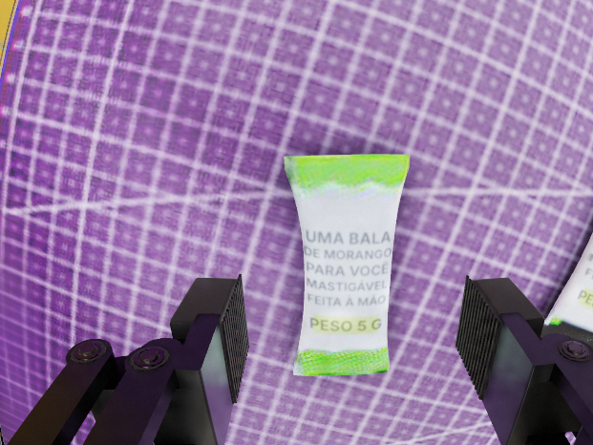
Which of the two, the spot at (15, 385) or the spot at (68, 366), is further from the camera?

Comparing how far the spot at (15, 385) and the spot at (68, 366) are from the camera, the farther is the spot at (15, 385).

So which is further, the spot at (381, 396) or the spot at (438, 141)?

Between the spot at (381, 396) and the spot at (438, 141), the one lying at greater depth is the spot at (381, 396).

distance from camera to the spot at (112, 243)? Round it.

The distance from the camera to the spot at (112, 243) is 11 centimetres.

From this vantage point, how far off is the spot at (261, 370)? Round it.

The camera sees the spot at (261, 370) at a depth of 12 centimetres.

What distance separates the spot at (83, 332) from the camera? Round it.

The depth of the spot at (83, 332) is 12 centimetres.

